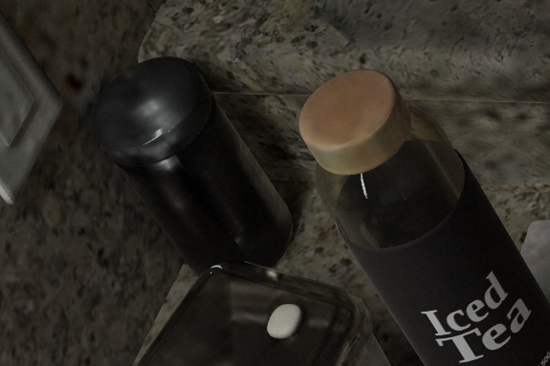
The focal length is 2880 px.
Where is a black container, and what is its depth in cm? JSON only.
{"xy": [231, 204], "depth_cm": 159.9}
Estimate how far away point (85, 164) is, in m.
1.593
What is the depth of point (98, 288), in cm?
160.6
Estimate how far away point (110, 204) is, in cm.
161.3
